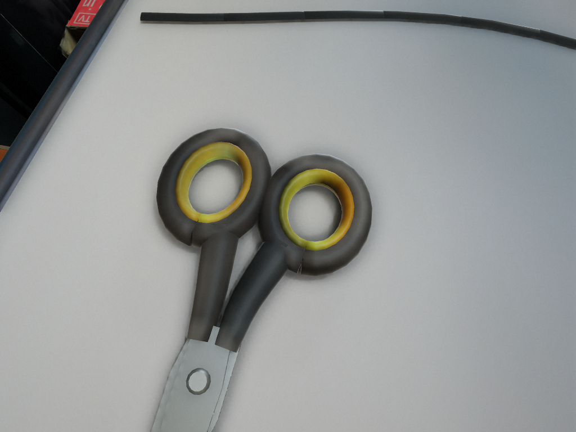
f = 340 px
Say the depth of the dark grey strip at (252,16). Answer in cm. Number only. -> 15
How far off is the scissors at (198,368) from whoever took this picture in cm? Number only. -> 9
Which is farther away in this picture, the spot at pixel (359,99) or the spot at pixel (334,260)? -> spot at pixel (359,99)
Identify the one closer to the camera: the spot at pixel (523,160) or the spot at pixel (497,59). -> spot at pixel (523,160)
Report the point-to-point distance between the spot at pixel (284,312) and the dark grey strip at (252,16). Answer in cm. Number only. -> 13
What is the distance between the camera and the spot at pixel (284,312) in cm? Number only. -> 10
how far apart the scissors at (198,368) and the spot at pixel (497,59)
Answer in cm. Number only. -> 17
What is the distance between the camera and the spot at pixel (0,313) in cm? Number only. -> 10
